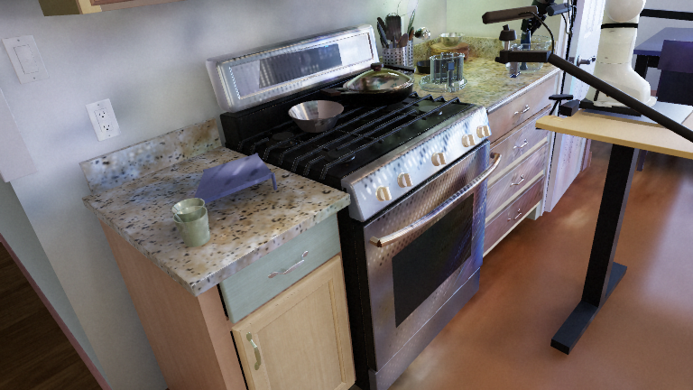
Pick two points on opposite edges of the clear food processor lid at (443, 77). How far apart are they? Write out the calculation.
Real size ~ 16.4 cm
Endpoints: (443, 52), (443, 92)
Apparent size = 92 - 52 = 40 px
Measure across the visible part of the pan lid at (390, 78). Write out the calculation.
Real size ~ 23.2 cm
Endpoints: (354, 78), (414, 78)
Apparent size = 414 - 354 = 60 px
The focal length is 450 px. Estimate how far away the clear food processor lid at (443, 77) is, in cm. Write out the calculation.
Distance from the camera = focal length * real size / apparent size = 450 * 16.4 / 40 = 184.5 cm
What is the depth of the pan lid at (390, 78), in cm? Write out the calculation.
Distance from the camera = focal length * real size / apparent size = 450 * 23.2 / 60 = 174.0 cm
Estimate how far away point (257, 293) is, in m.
1.12
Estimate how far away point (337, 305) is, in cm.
137.9
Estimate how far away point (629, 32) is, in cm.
152.8
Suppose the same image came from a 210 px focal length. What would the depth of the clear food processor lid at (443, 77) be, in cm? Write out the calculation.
Distance from the camera = focal length * real size / apparent size = 210 * 16.4 / 40 = 86.1 cm
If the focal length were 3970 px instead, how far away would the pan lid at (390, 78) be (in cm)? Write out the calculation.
Distance from the camera = focal length * real size / apparent size = 3970 * 23.2 / 60 = 1535.1 cm
